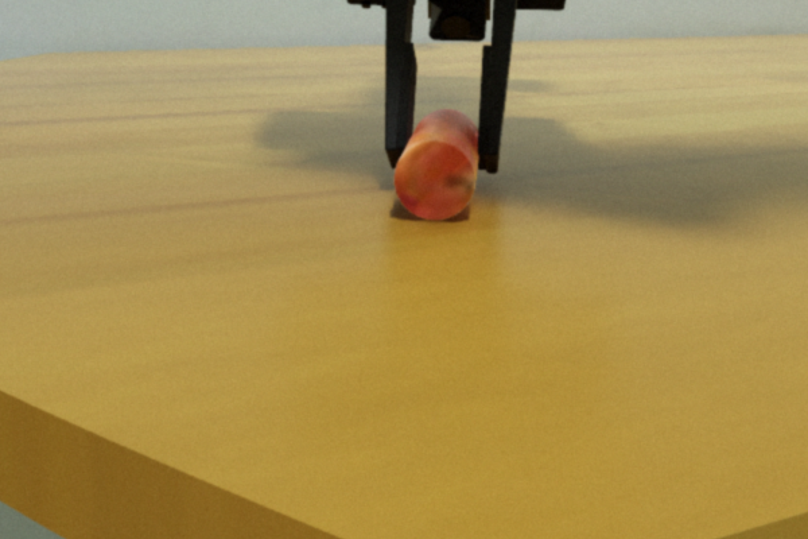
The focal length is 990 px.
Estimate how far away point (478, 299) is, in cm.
24.3
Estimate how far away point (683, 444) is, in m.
0.17
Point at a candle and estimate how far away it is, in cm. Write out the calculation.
Location: (431, 170)
Edge pixels: (405, 147), (475, 182)
Size in pixels = √((475 − 405)² + (182 − 147)²) = 78 px
True size ≈ 2.5 cm
Depth = focal length × true size / size in pixels = 990 × 2.5 / 78 = 31.7 cm
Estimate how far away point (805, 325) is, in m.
0.23
